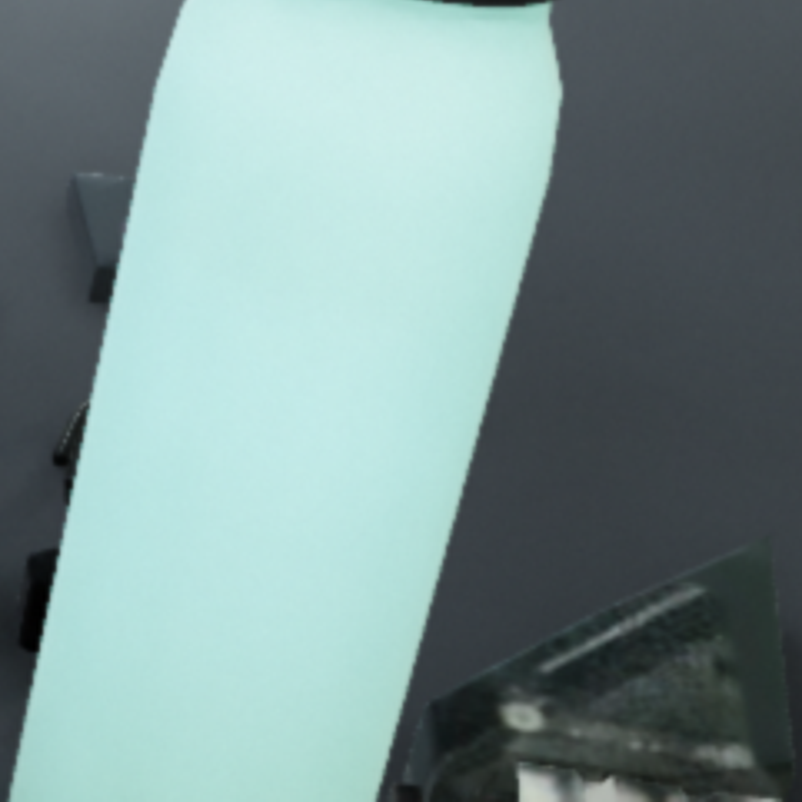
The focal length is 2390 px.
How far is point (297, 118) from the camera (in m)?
0.328
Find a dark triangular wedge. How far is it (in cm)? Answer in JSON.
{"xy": [667, 680], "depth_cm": 51.4}
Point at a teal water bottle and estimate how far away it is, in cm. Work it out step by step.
Pixel: (284, 587)
Endpoints: (99, 359), (475, 438)
Apparent size = √((475 - 99)² + (438 - 359)²) = 384 px
True size ≈ 5.8 cm
Distance from the camera = focal length · true size / apparent size = 2390 · 5.8 / 384 = 36.1 cm
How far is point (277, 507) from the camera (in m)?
0.347
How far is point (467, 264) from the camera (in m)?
0.338
